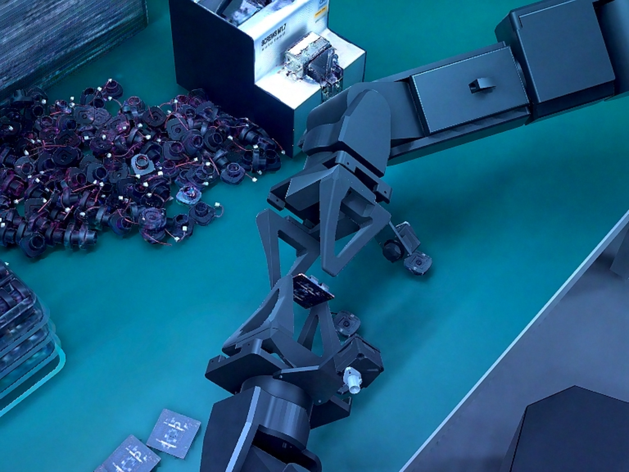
For this image, determine the depth of the dark circuit board @ (317,293). Answer: about 32.5 inches
From the viewpoint of this shot, is the point at (581,295) under 200 inches away? Answer yes or no. Answer: yes
Let me know the depth of the point at (604,353). Answer: about 73.2 inches
Which would the camera see as farther away: the point at (594,308) or the point at (56,414)? Answer: the point at (594,308)
Can you tell if the point at (335,46) is more than 100 inches away from the camera? Answer yes or no. Answer: no
